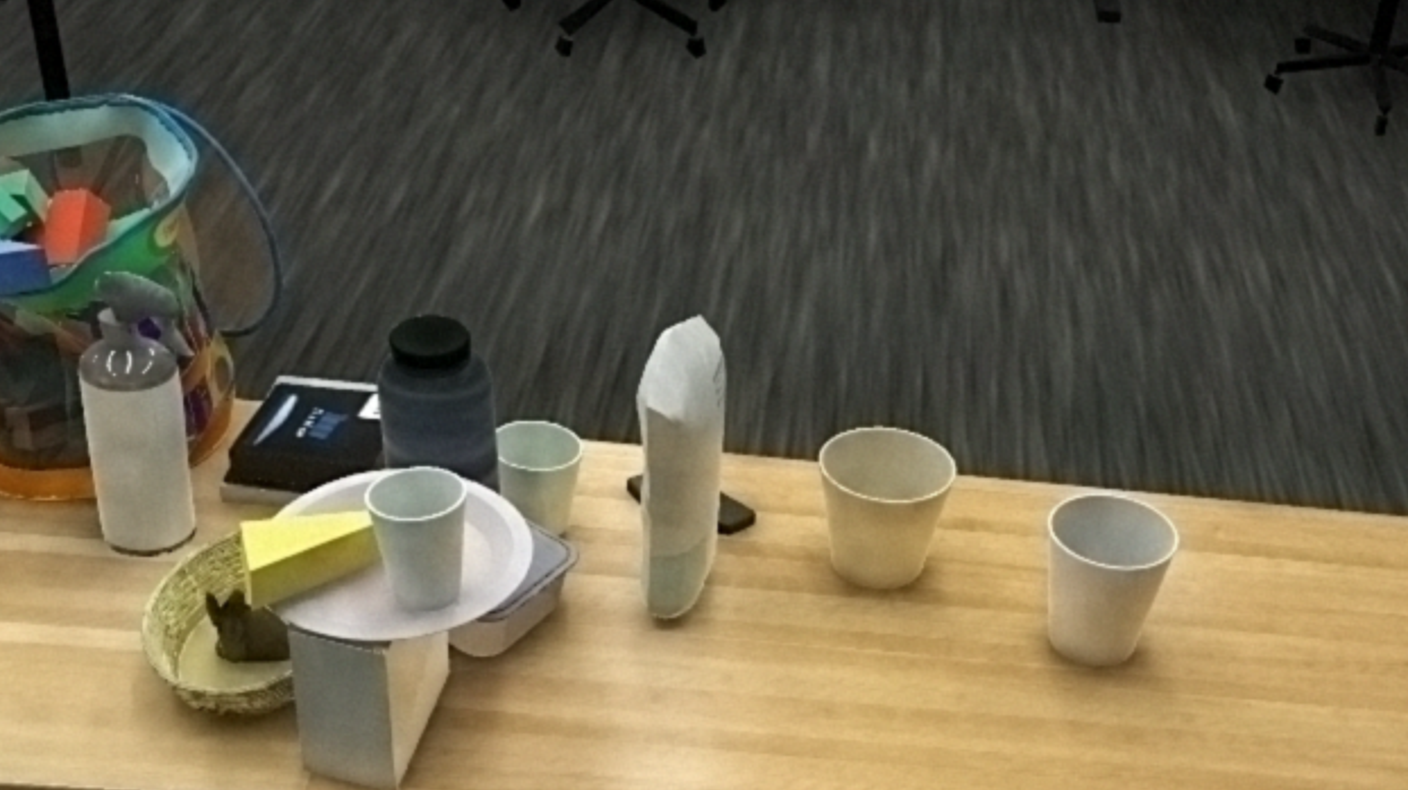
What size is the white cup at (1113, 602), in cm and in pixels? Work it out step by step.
True size ≈ 16.0 cm
Endpoints: (1113, 496), (1113, 664)
Size in the image = 664 − 496 = 168 px
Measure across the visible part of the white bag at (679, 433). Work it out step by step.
True size ≈ 27.7 cm
Endpoints: (671, 617), (684, 321)
Size in the image = √((684 − 671)² + (617 − 321)²) = 296 px
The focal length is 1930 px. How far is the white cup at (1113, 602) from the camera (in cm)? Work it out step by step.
Distance = focal length × true size ÷ size in the image = 1930 × 16.0 ÷ 168 = 183.8 cm
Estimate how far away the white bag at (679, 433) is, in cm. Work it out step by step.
Distance = focal length × true size ÷ size in the image = 1930 × 27.7 ÷ 296 = 180.6 cm
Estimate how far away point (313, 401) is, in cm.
195.6
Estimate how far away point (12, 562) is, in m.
1.764
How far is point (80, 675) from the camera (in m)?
1.654
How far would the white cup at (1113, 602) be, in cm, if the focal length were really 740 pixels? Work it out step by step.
Distance = focal length × true size ÷ size in the image = 740 × 16.0 ÷ 168 = 70.5 cm
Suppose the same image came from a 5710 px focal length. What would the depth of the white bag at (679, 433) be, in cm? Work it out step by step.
Distance = focal length × true size ÷ size in the image = 5710 × 27.7 ÷ 296 = 534.3 cm
